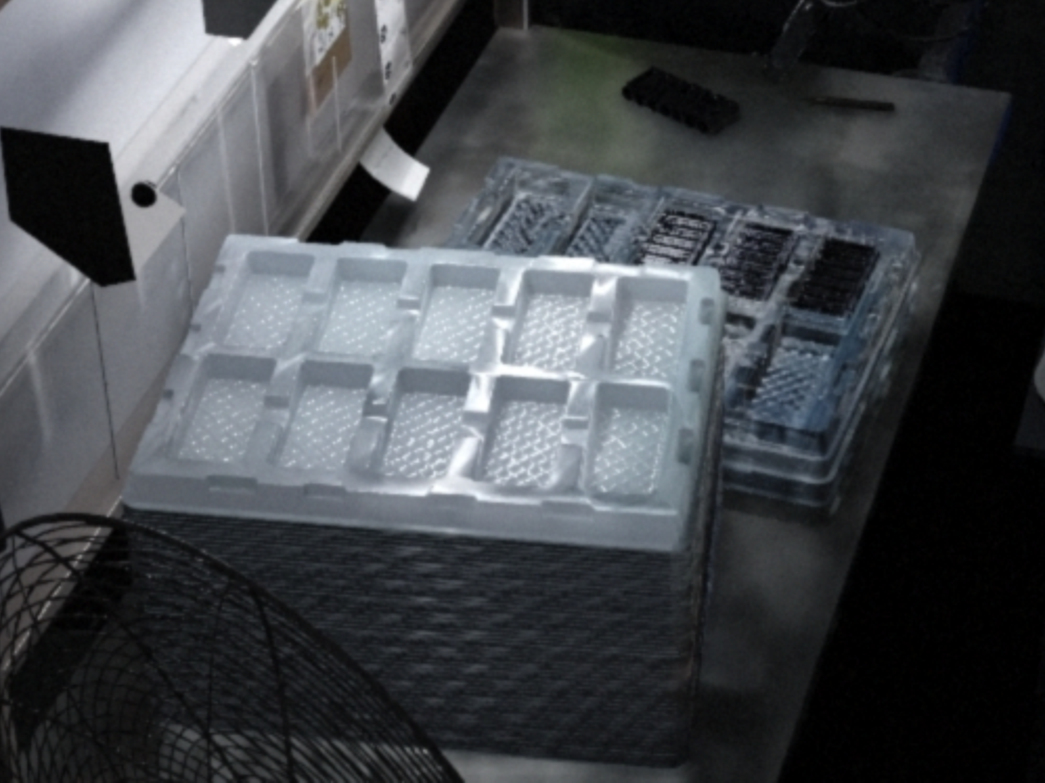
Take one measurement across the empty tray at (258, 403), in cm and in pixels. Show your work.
Actual size ≈ 52.8 cm
Edge pixels: (171, 367), (711, 410)
Size in the image = √((711 - 171)² + (410 - 367)²) = 542 px
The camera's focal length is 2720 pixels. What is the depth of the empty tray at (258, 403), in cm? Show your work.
Depth = focal length × actual size / size in the image = 2720 × 52.8 / 542 = 265.0 cm
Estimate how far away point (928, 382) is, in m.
3.608
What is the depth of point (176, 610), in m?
1.909
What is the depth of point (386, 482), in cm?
251.2
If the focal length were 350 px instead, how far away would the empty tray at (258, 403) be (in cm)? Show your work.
Depth = focal length × actual size / size in the image = 350 × 52.8 / 542 = 34.1 cm
